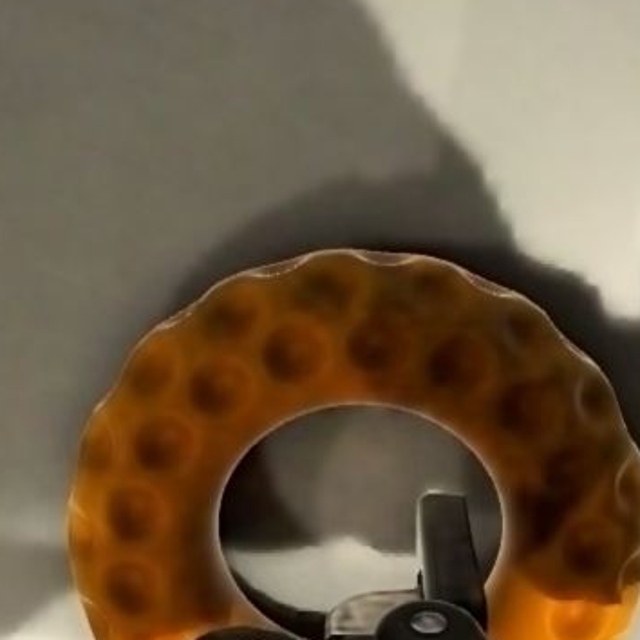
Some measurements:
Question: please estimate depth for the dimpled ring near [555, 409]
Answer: 0.154 m

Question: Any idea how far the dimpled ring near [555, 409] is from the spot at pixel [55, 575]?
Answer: 0.089 m

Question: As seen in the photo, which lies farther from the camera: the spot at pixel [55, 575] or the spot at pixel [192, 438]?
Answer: the spot at pixel [55, 575]

